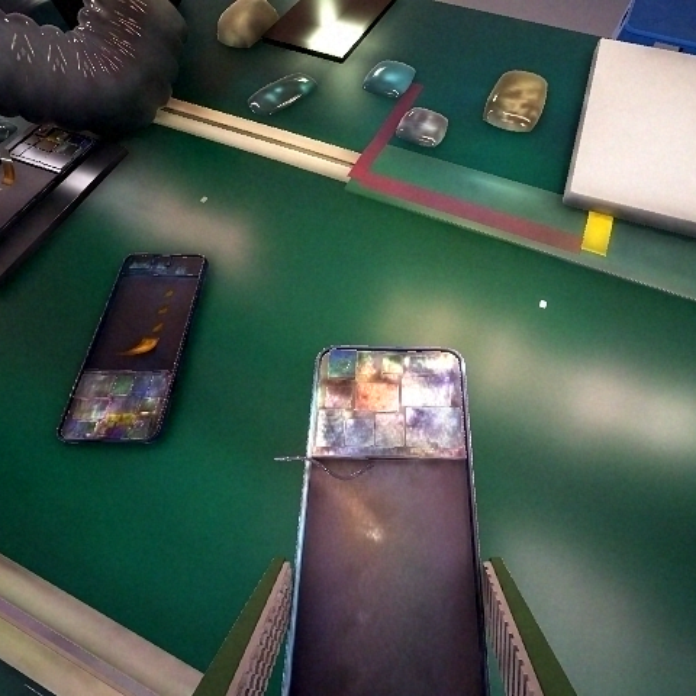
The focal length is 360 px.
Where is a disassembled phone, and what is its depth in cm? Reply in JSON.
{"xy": [424, 590], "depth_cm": 14.4}
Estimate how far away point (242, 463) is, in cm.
25.9
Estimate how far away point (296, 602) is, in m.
0.138
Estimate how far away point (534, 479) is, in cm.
25.6
